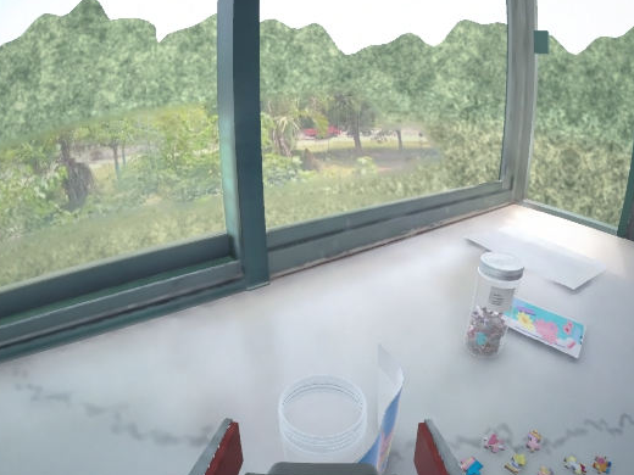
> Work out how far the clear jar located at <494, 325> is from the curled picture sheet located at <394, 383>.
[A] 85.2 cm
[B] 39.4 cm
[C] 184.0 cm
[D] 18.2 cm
D
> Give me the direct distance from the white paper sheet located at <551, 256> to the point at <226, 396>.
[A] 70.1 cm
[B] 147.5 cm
A
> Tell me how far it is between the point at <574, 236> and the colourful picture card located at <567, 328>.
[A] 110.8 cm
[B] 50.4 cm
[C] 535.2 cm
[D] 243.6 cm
B
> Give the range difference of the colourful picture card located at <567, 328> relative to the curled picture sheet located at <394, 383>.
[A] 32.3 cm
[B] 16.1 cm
B
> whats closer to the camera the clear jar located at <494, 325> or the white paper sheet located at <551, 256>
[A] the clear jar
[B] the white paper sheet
A
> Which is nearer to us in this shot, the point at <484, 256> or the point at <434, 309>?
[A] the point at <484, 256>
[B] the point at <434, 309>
A
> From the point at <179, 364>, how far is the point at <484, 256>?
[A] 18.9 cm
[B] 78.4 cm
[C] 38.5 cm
C
